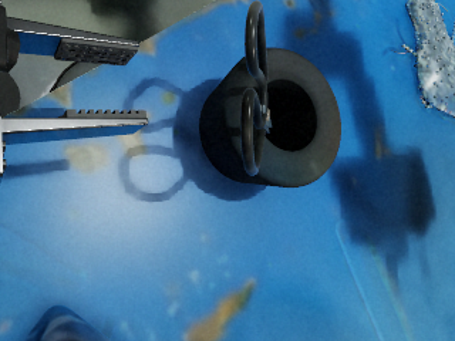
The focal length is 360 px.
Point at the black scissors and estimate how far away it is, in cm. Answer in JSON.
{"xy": [255, 40], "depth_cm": 19.3}
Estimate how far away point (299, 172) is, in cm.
28.8
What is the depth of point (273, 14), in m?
0.42
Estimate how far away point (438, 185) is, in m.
0.50
